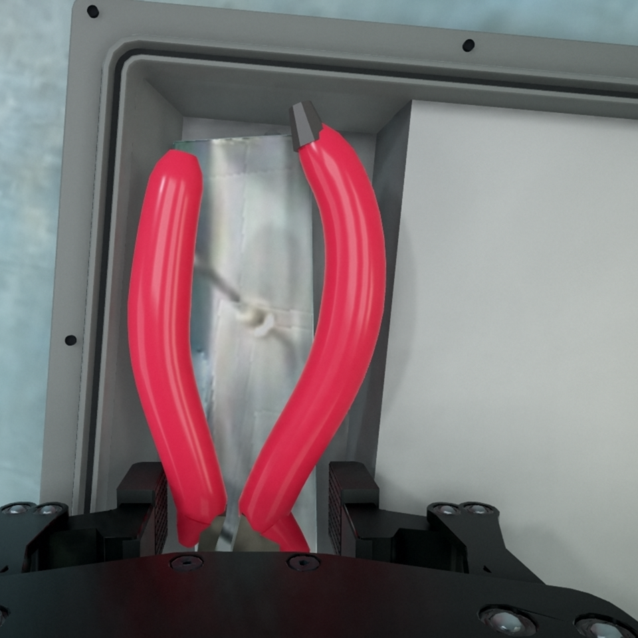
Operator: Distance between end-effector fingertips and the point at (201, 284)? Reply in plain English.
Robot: 0.055 m away.
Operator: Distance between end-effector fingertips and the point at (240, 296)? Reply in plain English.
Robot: 0.051 m away.
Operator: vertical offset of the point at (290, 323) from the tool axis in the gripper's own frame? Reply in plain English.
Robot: Shift 0.040 m up.
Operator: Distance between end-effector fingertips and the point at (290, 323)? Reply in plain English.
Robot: 0.045 m away.
